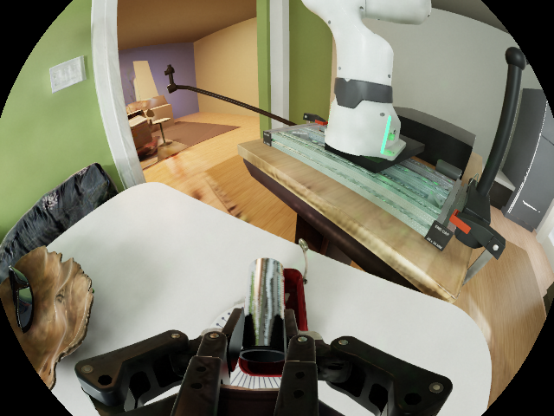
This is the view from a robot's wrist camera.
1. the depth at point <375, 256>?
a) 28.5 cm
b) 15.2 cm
a
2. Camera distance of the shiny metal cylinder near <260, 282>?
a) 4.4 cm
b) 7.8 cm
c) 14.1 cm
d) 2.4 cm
c
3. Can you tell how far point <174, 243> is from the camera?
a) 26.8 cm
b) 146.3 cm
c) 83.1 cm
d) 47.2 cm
a
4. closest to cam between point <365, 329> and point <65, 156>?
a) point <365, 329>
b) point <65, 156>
a
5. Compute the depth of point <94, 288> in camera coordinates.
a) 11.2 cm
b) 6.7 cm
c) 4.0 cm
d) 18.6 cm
d
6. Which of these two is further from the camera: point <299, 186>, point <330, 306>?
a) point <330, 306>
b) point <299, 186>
b
